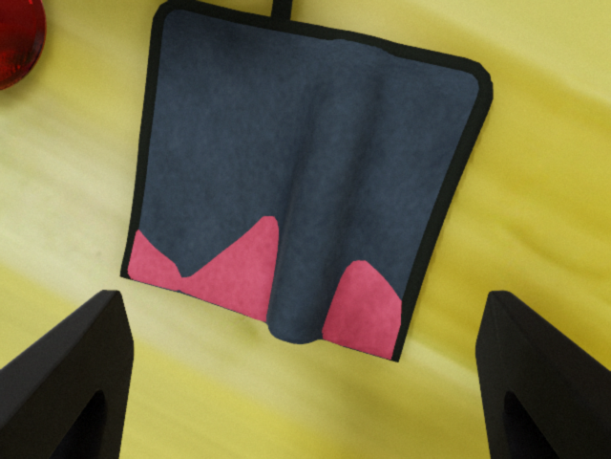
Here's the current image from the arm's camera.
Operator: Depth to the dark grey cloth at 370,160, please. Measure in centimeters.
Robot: 26.3 centimeters.
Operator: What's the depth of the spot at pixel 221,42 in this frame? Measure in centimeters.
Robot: 27.6 centimeters.
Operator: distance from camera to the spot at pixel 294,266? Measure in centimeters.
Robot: 25.8 centimeters.
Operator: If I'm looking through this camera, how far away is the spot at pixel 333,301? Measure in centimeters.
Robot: 27.2 centimeters.
